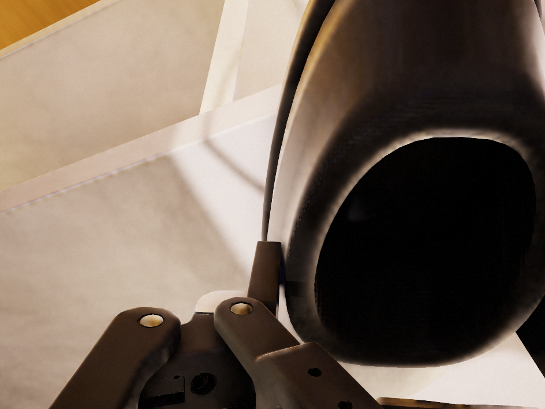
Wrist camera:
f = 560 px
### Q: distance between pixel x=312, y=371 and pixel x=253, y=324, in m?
0.022 meters

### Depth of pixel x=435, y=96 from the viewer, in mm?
97 millimeters

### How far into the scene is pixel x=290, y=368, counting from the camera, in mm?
94 millimeters

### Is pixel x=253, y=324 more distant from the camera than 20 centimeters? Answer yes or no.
No

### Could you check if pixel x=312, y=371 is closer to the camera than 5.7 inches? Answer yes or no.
Yes

